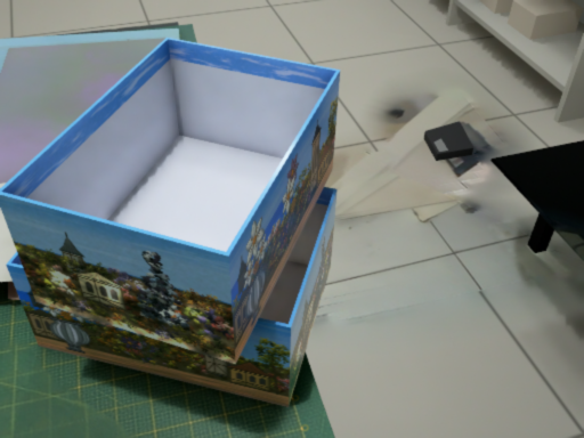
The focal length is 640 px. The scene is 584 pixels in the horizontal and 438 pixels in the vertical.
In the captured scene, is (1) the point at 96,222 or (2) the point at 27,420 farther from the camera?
(2) the point at 27,420

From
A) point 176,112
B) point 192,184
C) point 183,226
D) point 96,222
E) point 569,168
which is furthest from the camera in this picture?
point 569,168

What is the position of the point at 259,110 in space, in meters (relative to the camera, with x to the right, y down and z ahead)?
(-0.026, -0.088, 0.514)

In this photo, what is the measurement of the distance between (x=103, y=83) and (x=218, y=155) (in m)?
0.328

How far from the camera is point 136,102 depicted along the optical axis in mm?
477

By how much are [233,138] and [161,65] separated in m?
0.085

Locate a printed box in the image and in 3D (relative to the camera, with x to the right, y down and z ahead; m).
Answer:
(222, 154), at (-0.059, -0.055, 0.541)

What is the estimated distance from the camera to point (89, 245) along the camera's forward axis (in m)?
0.359

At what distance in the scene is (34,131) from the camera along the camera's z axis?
71.4 cm

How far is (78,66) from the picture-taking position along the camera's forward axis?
0.825 m

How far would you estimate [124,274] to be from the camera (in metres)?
0.365

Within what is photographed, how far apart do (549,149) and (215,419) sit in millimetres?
1225

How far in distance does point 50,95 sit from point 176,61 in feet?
1.079

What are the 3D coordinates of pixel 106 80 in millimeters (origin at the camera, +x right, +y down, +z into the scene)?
(-232, -174, 800)

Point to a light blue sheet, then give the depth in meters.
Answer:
(47, 40), 0.881 meters

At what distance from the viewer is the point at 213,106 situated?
52.8cm

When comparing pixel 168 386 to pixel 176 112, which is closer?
pixel 168 386

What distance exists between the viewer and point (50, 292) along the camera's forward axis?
15.97 inches

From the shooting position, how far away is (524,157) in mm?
1435
